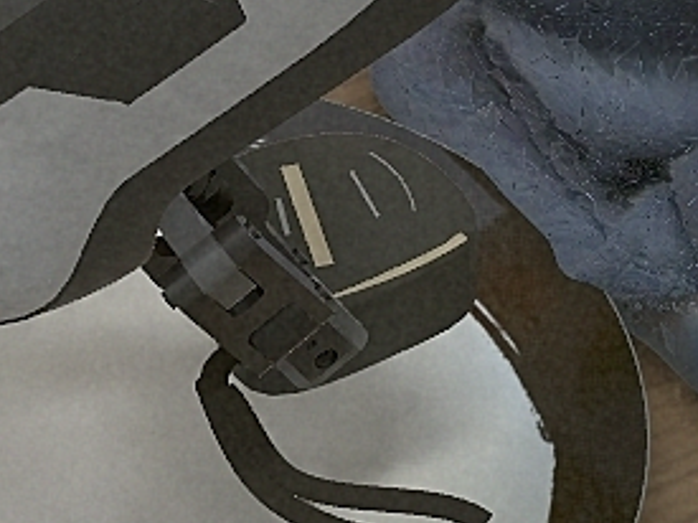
1. How far is pixel (503, 331) from where the picture was taken?
2.02 metres
2. Range to pixel (222, 255)?
1.82 metres
3. How far away from the viewer does pixel (275, 148) sit?
1.95 metres
4. Let me know the depth of pixel (100, 488).
1.98 metres
5. How far does pixel (544, 163) lie from the point of view of this shot?
2.02 metres
6. What depth would a depth sensor at the camera report for pixel (455, 49)?
2.06 metres
7. Find the distance between pixel (455, 49) and pixel (222, 255).
0.25 metres
8. Given 4.3 metres, is pixel (402, 171) nearer the camera than that? Reply YES or NO.
YES
